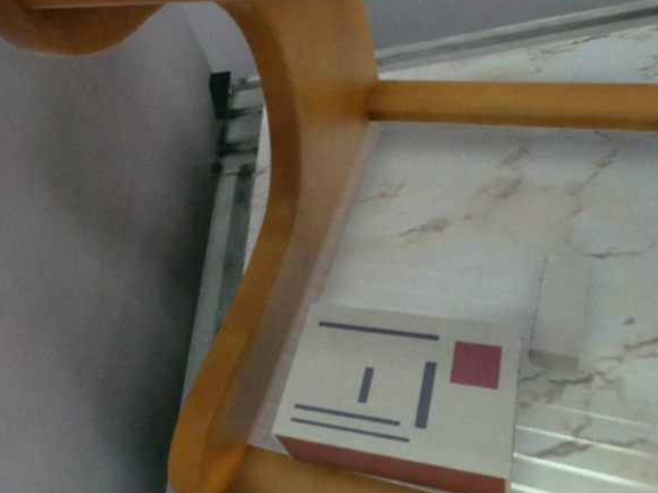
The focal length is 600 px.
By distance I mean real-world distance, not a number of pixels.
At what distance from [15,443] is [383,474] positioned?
10.6 centimetres

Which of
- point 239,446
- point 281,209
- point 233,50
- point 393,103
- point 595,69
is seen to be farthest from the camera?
point 233,50

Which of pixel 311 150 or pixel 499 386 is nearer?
pixel 499 386

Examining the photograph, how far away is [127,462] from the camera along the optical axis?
22.8 centimetres

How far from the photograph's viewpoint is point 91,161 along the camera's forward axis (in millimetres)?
228

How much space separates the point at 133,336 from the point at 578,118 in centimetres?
19.5

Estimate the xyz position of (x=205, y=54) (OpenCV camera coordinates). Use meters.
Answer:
(-0.075, -0.116, 0.360)

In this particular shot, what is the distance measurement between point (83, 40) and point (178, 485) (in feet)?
0.39

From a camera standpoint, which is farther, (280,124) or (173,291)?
(173,291)

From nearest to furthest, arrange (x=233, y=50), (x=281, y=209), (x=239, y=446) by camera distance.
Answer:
(x=239, y=446) → (x=281, y=209) → (x=233, y=50)

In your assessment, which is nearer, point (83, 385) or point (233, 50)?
point (83, 385)

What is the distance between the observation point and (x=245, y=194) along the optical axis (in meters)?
0.31

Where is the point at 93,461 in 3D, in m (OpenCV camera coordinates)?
(-0.082, 0.075, 0.208)

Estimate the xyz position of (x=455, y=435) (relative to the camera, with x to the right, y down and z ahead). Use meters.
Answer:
(0.032, 0.048, 0.152)

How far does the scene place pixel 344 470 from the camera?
17.7 centimetres

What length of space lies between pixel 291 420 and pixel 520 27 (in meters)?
0.27

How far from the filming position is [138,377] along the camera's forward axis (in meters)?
0.24

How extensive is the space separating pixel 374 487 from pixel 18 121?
0.16 meters

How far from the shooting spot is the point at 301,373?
0.565 feet

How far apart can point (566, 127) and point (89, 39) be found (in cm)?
18.7

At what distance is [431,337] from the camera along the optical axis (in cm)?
17.0

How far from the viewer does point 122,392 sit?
23.1 cm

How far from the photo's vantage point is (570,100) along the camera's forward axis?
237mm
